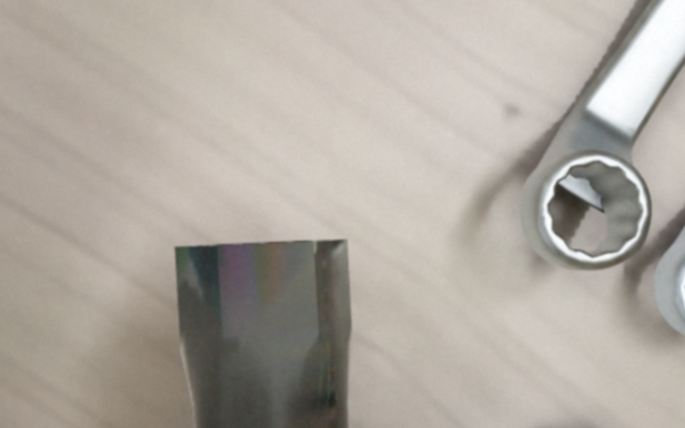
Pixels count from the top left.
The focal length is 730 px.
how far the silver ring wrench at 670,16 from the spot at 208,201
Roughly is fine. Write numbers in words. eleven centimetres
Can you measure the grey long tube spanner at 248,321 to the spot at 255,192? Roughly is fine. Write numbers in words. eight centimetres
The silver ring wrench at 670,16 vs the grey long tube spanner at 248,321: is the first one nearer the camera? no
Find the distance between the spot at 222,212 and the camera. Roughly is fine. Write numbers in words. seventeen centimetres
What depth does the camera see the spot at 496,62 at? Roughly is fine. Write numbers in words. eighteen centimetres
How far off is the spot at 496,62 from the spot at 412,404? Roughly is fine. Write numbers in words. eight centimetres
What's the camera's distance to the spot at 255,192? Roughly is fine. Write numbers in words. seventeen centimetres
Is the separation between the spot at 461,173 and the camera under 11 centimetres? no
